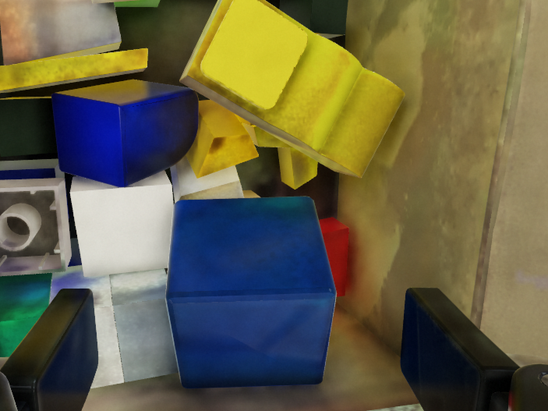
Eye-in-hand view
<question>How far would I have to move to get from the spot at (512, 304) to the dark blue curved brick near (99, 118) in a straight line (cm)? Number only.</question>
<answer>13.5</answer>
<question>closest to cam between the hollow square brick near (26, 242) and the spot at (222, 150)?</question>
<answer>hollow square brick near (26, 242)</answer>
<question>If I'm looking through this camera, how far away is the spot at (262, 239) (cm)? Number only.</question>
<answer>15.7</answer>
<question>In this photo, does the dark blue curved brick near (99, 118) lie less than 9 centimeters from the point the shot was taken from?</question>
<answer>nope</answer>
<question>Measure how far the thin yellow block near (75, 65) and the yellow curved brick near (338, 104) are from each other. Report lengths in cm. Number only.</question>
<answer>8.6</answer>
<question>Range to the yellow curved brick near (338, 104) (cm)? Number only.</question>
<answer>17.1</answer>
<question>What depth does the camera see the thin yellow block near (75, 65) at (cm)? Number only.</question>
<answer>15.7</answer>
<question>Work out how far the spot at (470, 63) is from the camera's viewpoint. Report lengths in cm. Number only.</question>
<answer>15.2</answer>
